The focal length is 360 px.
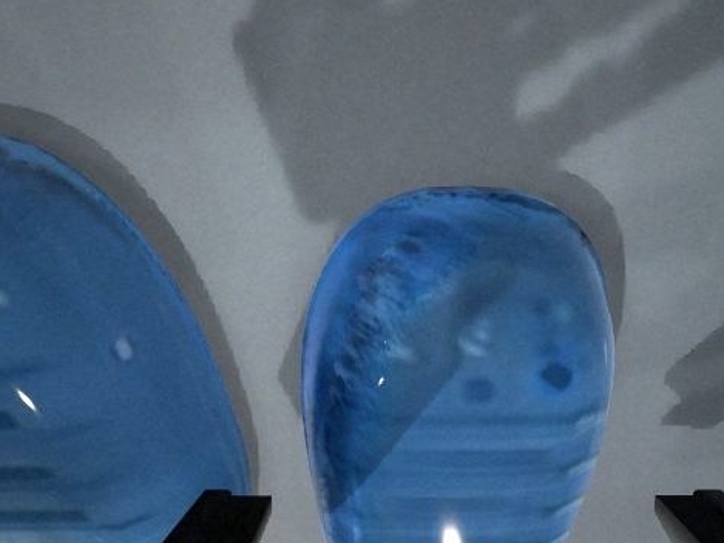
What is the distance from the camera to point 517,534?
64 mm

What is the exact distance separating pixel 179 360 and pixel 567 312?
0.06 meters

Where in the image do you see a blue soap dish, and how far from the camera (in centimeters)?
(443,437), 5.3 centimeters

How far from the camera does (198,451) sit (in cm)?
7.5

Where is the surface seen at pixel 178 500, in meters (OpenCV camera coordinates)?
(-0.033, 0.043, 0.074)

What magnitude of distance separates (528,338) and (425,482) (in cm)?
3.1

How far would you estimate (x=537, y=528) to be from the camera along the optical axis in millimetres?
62

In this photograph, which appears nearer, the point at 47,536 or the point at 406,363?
the point at 406,363

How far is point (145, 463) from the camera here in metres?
0.07

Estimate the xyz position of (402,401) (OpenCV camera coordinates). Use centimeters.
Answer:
(0.7, 1.8, 5.0)

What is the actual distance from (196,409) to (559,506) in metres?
0.07

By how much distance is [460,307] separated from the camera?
0.04 meters

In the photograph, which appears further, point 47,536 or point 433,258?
point 47,536

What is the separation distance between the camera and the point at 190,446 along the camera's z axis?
0.239 feet

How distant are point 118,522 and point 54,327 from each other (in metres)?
0.04

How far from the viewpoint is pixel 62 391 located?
0.06 m

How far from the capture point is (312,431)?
65 mm

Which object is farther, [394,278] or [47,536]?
[47,536]
